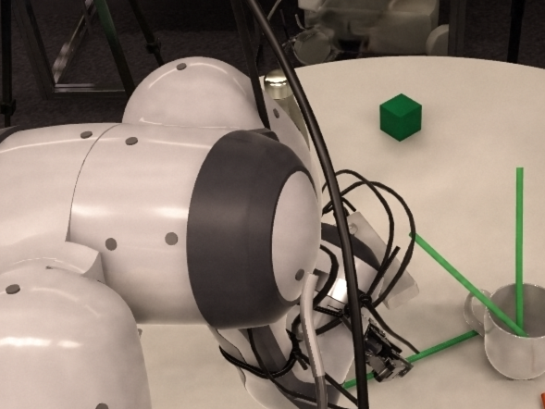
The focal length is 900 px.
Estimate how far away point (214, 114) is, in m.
0.528
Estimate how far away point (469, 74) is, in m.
1.587
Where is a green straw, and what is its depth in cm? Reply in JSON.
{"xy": [427, 352], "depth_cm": 113.6}
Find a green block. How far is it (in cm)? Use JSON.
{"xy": [403, 108], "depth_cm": 144.5}
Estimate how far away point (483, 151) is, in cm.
142.9
